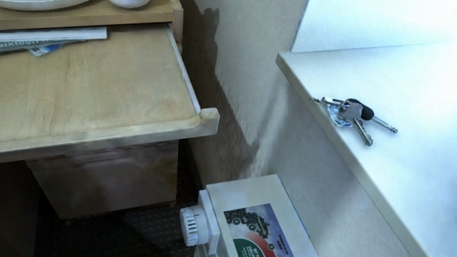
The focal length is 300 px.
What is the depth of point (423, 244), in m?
0.242
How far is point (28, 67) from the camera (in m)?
0.476
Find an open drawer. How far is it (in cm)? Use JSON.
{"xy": [5, 92], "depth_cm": 43.7}
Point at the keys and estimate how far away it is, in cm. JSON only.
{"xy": [337, 114], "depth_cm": 32.3}
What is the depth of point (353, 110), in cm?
32.0
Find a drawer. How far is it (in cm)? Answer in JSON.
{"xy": [133, 179], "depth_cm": 89.5}
